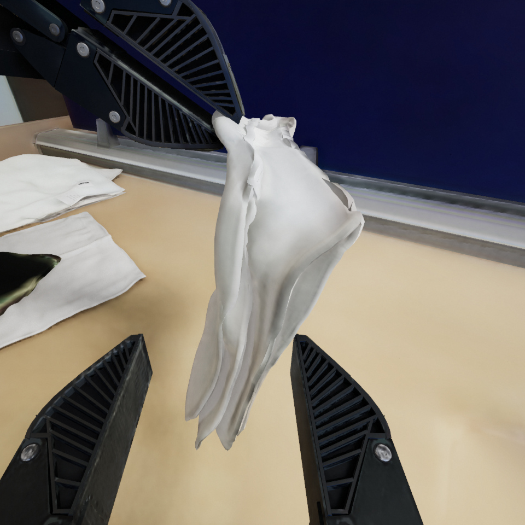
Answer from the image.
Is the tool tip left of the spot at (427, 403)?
yes
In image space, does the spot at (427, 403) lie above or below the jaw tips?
below
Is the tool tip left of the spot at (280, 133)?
yes
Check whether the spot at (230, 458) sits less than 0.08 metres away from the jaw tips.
no
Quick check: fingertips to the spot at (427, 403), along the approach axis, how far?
~70 millimetres
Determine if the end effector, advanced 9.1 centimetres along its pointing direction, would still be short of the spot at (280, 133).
no
